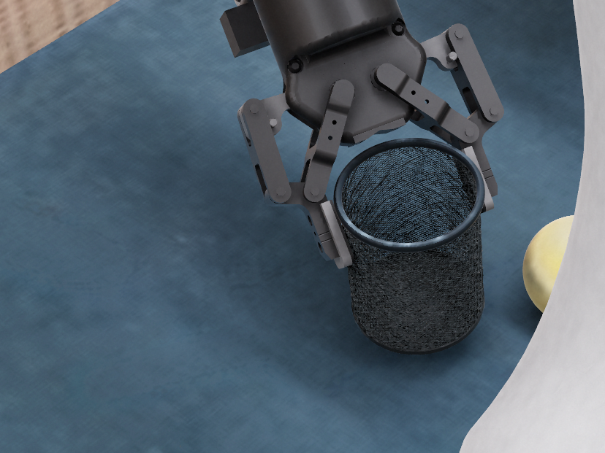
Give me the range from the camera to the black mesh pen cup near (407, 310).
~961mm
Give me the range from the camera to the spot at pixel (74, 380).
~1018mm
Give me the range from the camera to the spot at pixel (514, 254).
~1077mm
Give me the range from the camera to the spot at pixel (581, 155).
~1140mm
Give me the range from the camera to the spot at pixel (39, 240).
~1104mm
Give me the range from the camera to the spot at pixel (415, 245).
~917mm
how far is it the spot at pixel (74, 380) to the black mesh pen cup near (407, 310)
~207mm
